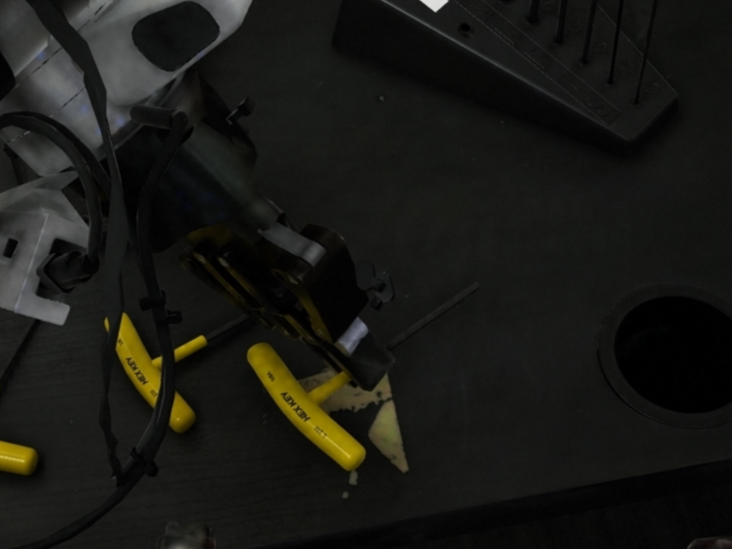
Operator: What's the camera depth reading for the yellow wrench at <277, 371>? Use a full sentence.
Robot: The yellow wrench at <277, 371> appears at a camera distance of 606 millimetres.
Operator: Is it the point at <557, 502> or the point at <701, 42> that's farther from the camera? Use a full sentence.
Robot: Of the point at <557, 502> and the point at <701, 42>, the one farther from the camera is the point at <701, 42>.
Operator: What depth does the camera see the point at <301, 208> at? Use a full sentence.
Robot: In camera coordinates, the point at <301, 208> has a depth of 726 millimetres.
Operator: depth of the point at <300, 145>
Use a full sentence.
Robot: The point at <300, 145> lies at roughly 752 millimetres from the camera.
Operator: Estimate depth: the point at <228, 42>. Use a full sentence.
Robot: The estimated depth of the point at <228, 42> from the camera is 800 millimetres.
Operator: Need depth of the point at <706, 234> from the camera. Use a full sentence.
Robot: The camera is separated from the point at <706, 234> by 717 millimetres.
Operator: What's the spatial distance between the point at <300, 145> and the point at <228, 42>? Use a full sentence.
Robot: The distance separating the point at <300, 145> and the point at <228, 42> is roughly 97 millimetres.
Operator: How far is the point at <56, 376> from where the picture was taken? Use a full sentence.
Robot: The point at <56, 376> has a depth from the camera of 664 millimetres.
